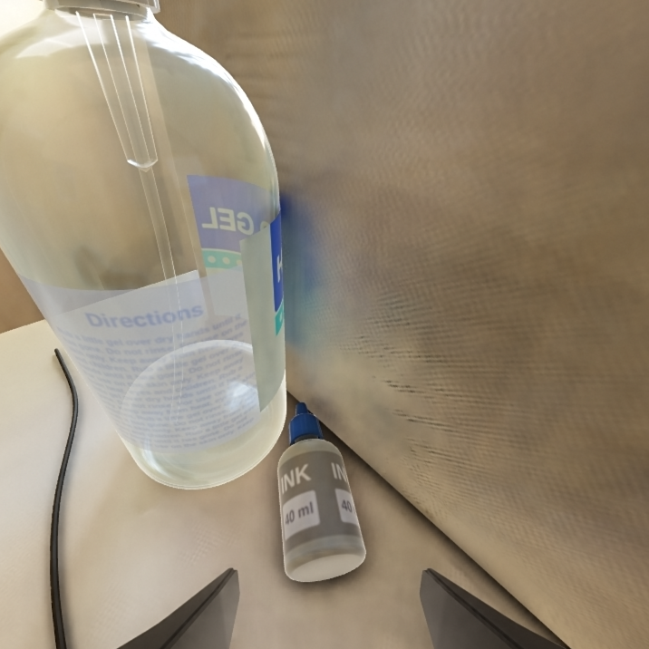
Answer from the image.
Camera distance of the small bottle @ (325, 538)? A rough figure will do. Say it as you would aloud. Thirteen centimetres
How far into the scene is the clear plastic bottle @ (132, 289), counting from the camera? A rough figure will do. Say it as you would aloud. Nine centimetres
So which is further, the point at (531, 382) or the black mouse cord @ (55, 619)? The black mouse cord @ (55, 619)
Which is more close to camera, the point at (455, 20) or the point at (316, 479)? The point at (455, 20)
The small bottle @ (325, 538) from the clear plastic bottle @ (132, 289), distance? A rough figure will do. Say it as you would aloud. Twelve centimetres
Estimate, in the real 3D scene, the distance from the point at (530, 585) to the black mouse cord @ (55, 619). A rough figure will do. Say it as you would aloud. Twenty centimetres
